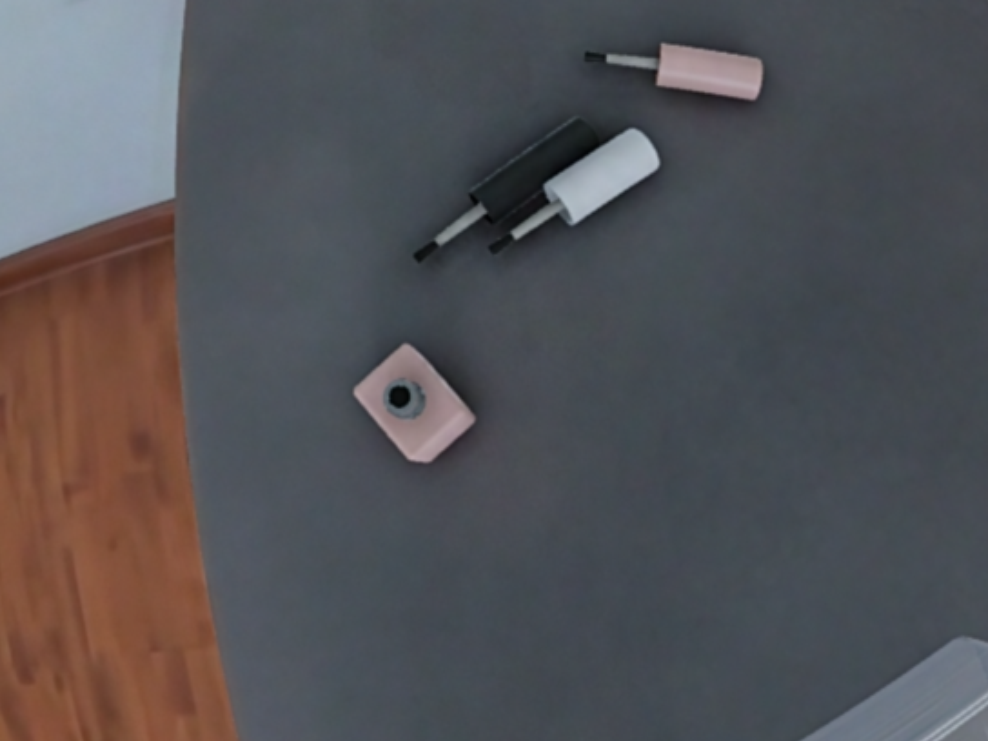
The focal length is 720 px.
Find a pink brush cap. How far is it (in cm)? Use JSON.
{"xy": [689, 73], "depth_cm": 25.3}
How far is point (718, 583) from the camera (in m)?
0.265
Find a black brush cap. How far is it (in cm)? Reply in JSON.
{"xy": [516, 178], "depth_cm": 25.1}
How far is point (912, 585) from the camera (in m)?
0.264
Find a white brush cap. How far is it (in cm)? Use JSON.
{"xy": [632, 151], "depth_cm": 24.9}
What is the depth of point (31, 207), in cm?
79.7
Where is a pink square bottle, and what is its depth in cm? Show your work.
Position in the image: (398, 385)
Opposite edges: (385, 430), (442, 380)
Size in the image = √((442 - 385)² + (430 - 380)²) = 76 px
Actual size ≈ 2.5 cm
Depth = focal length × actual size / size in the image = 720 × 2.5 / 76 = 23.7 cm
